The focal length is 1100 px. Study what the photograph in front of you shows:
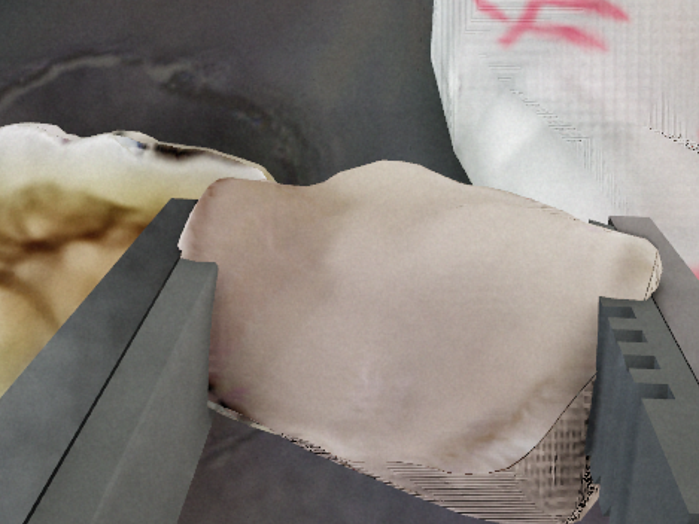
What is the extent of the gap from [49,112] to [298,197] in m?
0.126

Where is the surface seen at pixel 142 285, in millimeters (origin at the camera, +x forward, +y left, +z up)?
(78, 14, -2)

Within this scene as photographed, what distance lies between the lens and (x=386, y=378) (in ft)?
0.260

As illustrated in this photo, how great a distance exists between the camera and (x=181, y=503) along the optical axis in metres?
0.072

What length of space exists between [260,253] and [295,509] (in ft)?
0.327

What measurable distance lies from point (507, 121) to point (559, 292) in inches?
3.66

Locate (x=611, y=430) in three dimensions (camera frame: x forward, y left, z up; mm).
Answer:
(71, -17, -11)

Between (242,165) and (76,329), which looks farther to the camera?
(242,165)

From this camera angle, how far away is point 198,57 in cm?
20.5

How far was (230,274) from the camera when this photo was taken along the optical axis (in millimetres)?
83

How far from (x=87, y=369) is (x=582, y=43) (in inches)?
3.83

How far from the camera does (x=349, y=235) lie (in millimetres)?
88

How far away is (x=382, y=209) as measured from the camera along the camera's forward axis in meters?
0.089

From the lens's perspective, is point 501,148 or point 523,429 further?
point 501,148

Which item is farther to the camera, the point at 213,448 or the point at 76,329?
the point at 213,448

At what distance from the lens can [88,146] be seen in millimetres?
172

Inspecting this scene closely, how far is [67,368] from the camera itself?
0.213 feet
